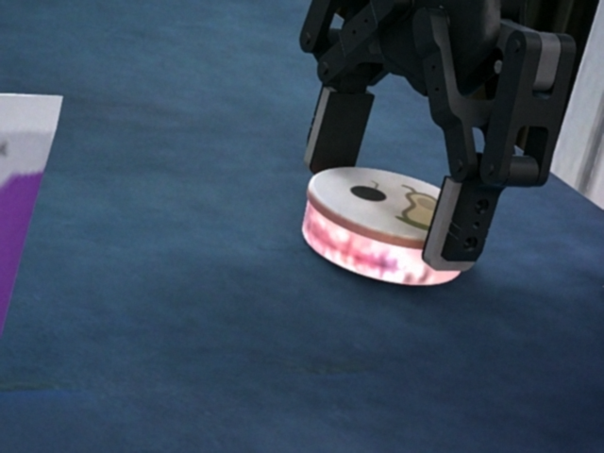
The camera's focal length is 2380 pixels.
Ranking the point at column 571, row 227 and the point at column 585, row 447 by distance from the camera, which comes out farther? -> The point at column 571, row 227
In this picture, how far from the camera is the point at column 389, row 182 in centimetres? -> 99.3 cm
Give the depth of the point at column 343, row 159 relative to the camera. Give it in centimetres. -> 100.1 cm
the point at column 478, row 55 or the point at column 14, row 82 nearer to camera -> The point at column 478, row 55
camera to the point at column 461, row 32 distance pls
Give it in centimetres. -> 91.2 cm
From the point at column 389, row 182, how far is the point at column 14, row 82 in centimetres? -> 18.6 cm
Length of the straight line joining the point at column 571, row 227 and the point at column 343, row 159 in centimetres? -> 12.3 cm
